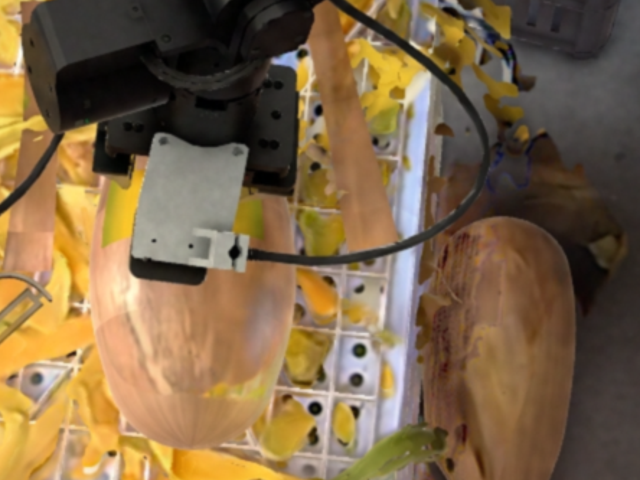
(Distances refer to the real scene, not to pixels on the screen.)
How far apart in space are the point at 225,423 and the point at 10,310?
186 millimetres

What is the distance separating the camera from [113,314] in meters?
1.053

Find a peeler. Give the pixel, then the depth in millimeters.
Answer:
(26, 280), 1142 millimeters

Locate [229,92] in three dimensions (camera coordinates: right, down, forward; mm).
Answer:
(-46, -75, 871)

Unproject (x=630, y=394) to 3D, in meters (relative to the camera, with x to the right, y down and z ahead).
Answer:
(0.255, 0.127, 1.413)

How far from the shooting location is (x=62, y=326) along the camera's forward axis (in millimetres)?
1174

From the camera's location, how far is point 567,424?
141.0cm

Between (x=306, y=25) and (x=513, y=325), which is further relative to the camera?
(x=513, y=325)

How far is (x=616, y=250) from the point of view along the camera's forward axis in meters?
1.452

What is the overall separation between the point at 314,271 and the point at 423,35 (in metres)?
0.190

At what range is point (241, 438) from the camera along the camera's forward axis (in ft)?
3.740

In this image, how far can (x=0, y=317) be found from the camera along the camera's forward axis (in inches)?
44.78

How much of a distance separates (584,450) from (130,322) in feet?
1.653

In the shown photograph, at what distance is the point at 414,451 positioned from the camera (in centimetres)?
113.5

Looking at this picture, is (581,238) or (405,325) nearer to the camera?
(405,325)

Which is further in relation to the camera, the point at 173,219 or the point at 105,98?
the point at 173,219

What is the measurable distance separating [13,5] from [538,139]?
19.16 inches

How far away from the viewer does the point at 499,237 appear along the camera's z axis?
4.407 ft
